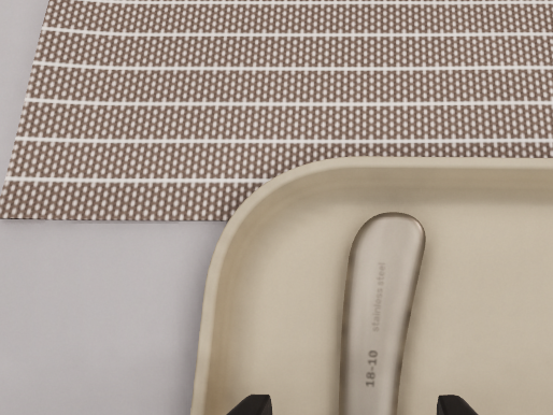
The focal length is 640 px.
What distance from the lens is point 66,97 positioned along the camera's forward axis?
20.2 cm

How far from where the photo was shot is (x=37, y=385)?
0.548 feet

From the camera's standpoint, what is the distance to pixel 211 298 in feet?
0.502

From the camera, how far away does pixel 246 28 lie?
0.206m

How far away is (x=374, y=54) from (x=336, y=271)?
0.238ft

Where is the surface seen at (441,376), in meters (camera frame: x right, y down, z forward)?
(0.040, 0.041, 0.148)

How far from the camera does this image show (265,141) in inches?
7.37

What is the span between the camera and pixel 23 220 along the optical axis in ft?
0.617

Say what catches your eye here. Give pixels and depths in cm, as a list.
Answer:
- silver table knife (391, 255): 15.6 cm

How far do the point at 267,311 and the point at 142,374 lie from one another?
0.034 meters

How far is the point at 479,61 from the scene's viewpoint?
7.46 inches

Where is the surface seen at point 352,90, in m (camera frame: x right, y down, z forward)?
(0.023, -0.035, 0.191)

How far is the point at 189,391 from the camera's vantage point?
6.32 inches
